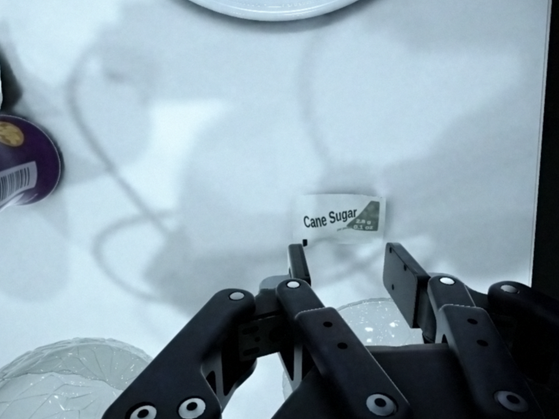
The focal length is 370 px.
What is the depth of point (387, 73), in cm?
19.6
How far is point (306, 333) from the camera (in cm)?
9.5
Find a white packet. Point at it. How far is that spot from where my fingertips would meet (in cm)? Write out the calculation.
Where the fingertips would meet: pixel (342, 260), depth ≈ 17.3 cm
White packet: pixel (358, 221), depth ≈ 20.7 cm
Ahead = object depth − fingertip depth = 20.7 − 17.3 = 3.4 cm
Right of the fingertips ≈ 1.4 cm
Down from the fingertips ≈ -1.7 cm
Distance = √(ahead² + right² + down²) = √(3.4² + 1.4² + (-1.7)²) = 4.1 cm
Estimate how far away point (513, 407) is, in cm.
7.0
